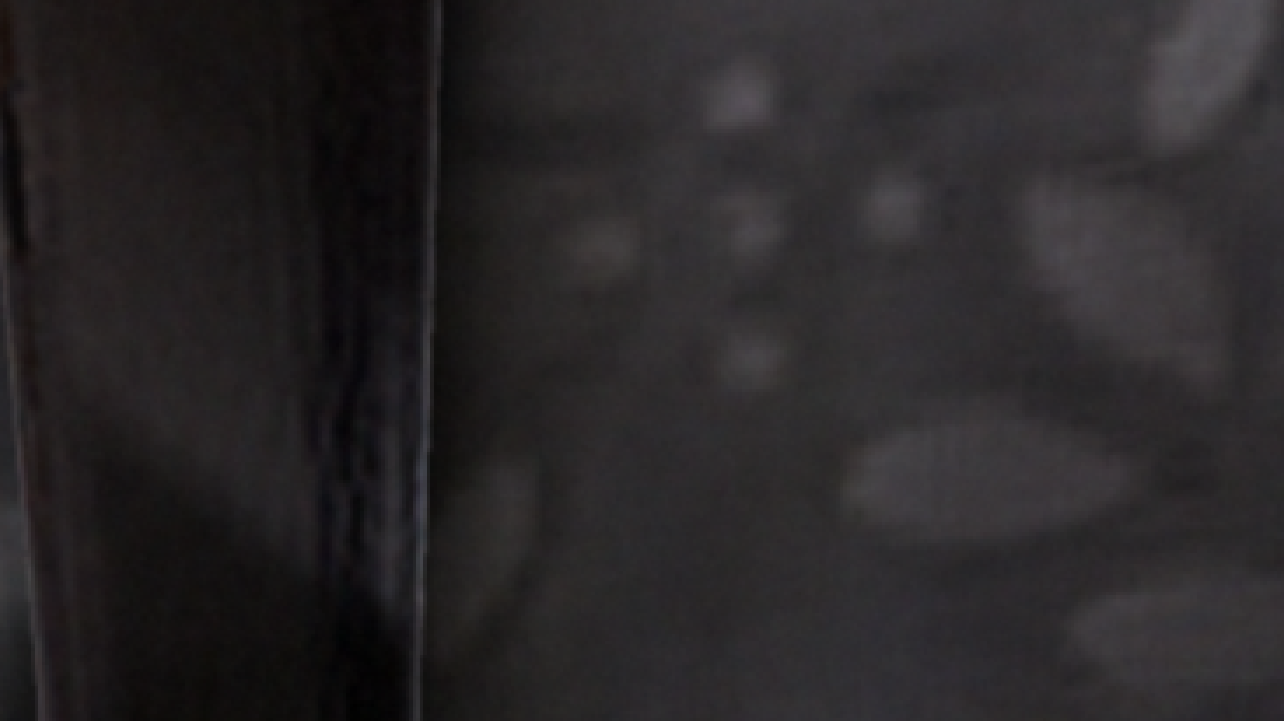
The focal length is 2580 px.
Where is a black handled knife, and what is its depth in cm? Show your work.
Pixel: (194, 631)
Endpoints: (25, 507), (425, 507)
Apparent size = 425 - 25 = 400 px
Physical size ≈ 1.5 cm
Depth = focal length × physical size / apparent size = 2580 × 1.5 / 400 = 9.7 cm
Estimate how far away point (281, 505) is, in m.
0.097
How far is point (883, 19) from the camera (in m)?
0.105
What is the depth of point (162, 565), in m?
0.098
